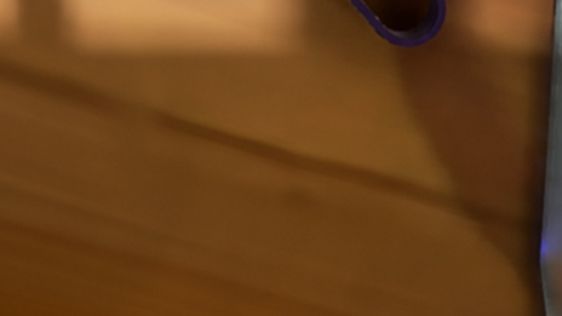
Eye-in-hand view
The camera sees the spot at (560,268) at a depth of sixteen centimetres.
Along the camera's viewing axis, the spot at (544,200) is fifteen centimetres out.
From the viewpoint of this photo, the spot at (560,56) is fourteen centimetres away.
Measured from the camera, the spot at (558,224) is fifteen centimetres away.
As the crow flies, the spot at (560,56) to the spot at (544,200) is three centimetres.
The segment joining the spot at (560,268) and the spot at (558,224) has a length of one centimetre.
